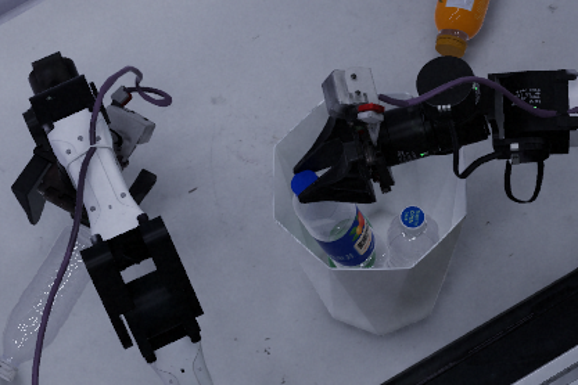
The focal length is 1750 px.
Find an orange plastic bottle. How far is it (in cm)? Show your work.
Location: (456, 11)
Opposite edges: (435, 9), (483, 18)
Size in the image = √((483 - 435)² + (18 - 9)²) = 49 px
Actual size ≈ 6.3 cm
Distance from the camera = focal length × actual size / size in the image = 1750 × 6.3 / 49 = 225.0 cm
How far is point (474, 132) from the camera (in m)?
1.743
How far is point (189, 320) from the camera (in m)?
1.795
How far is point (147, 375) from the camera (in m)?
2.148
